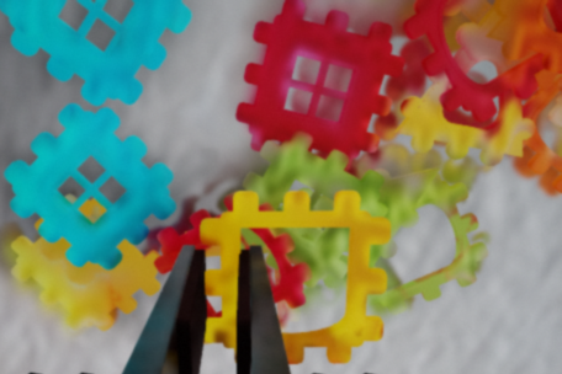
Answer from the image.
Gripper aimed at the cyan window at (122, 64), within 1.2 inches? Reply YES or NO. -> NO
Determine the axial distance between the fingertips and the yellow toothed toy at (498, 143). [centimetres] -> Roughly 5.1 centimetres.
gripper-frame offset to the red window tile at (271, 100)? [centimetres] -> Shift 1.6 centimetres to the right, 4.8 centimetres up and 5.4 centimetres forward.
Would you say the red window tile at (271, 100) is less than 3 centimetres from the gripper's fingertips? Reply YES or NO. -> NO
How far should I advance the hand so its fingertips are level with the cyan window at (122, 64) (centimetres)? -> The cyan window at (122, 64): 5.3 centimetres.
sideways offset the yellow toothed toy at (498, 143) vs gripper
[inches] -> Estimate: 3.9 inches to the right.
